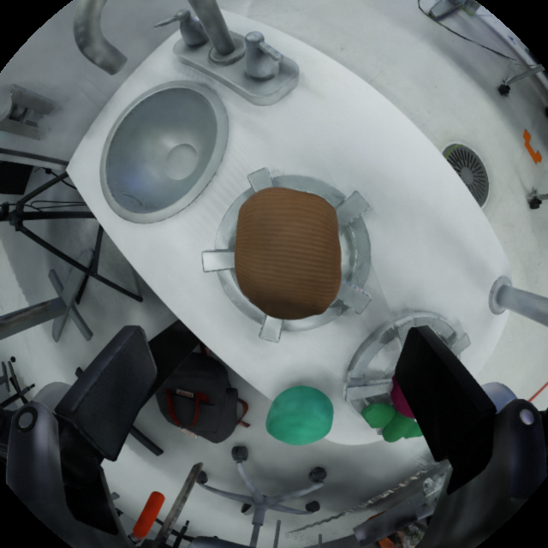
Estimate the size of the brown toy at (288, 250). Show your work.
Actual size: about 7.2 cm
Opposite edges: (288, 188), (288, 320)
Size in the image = 320 - 188 = 132 px
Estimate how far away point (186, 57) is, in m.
0.159
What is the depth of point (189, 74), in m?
0.178
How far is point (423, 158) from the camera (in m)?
0.169
